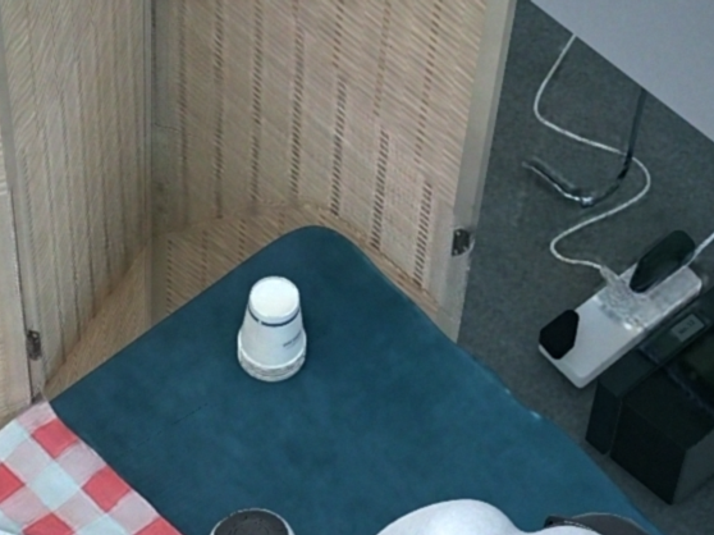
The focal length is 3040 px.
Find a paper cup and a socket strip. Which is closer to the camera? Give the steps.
Paper cup: pixel (266, 342), depth ≈ 327.6 cm
Socket strip: pixel (626, 307), depth ≈ 425.1 cm
Compare the depths: 327.6 < 425.1
Answer: paper cup
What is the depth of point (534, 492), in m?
3.266
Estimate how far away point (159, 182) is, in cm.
374.9
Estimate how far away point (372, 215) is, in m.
3.453
